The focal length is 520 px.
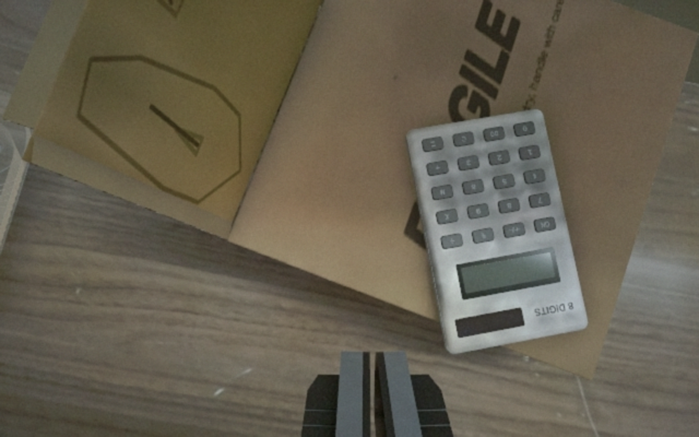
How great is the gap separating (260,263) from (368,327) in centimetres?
6.8

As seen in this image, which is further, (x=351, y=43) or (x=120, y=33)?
(x=351, y=43)

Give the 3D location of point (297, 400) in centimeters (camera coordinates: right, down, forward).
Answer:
(-2.8, 9.7, 28.0)

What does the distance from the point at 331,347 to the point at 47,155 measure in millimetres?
186

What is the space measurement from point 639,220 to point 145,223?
0.790ft

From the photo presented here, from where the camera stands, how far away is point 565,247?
19.9 centimetres

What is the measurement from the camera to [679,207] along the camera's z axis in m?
0.298

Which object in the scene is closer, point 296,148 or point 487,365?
point 296,148

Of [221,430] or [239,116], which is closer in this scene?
[239,116]

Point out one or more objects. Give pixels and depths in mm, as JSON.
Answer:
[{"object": "calculator", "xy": [509, 254], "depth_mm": 198}]

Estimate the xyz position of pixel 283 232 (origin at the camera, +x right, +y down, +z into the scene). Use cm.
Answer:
(-2.5, 0.5, 20.2)

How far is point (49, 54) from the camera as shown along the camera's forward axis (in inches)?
5.48

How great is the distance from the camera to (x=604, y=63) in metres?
0.215

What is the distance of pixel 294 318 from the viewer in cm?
28.5

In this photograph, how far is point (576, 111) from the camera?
211 millimetres

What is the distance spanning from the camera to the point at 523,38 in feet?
0.698

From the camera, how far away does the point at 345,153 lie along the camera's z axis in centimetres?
20.5

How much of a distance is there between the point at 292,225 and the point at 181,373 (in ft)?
0.425
